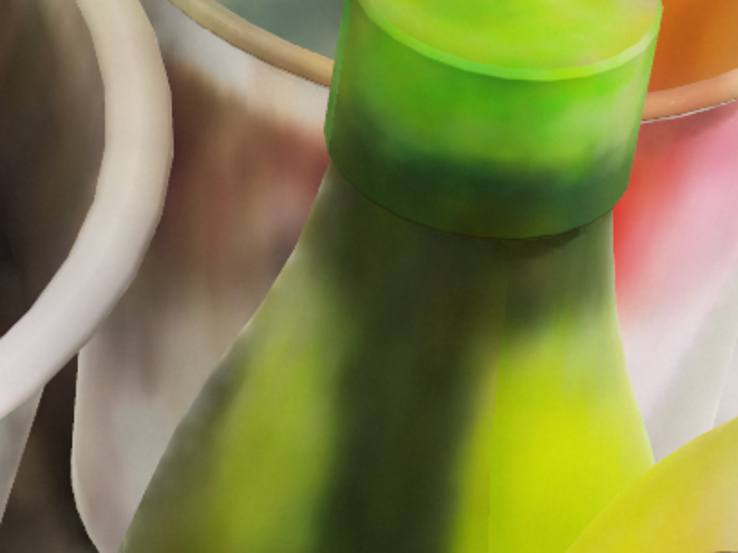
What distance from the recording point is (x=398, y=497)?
0.595 metres

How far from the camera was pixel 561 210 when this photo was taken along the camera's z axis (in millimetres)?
581

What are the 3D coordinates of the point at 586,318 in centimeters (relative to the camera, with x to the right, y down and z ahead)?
(2.3, 0.5, 59.6)

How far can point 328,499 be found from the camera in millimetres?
597

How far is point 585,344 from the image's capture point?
0.597 m

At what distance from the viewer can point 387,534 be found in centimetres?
59.6

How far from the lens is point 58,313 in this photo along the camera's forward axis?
2.177 ft

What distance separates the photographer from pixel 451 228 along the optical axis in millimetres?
581

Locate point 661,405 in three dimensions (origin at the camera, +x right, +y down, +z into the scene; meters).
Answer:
(0.040, 0.018, 0.765)

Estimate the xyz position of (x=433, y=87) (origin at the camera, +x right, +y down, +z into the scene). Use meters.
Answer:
(0.007, -0.020, 0.572)

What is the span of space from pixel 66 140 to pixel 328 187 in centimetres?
13.1

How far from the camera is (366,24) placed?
0.576 meters

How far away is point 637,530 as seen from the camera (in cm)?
55.8
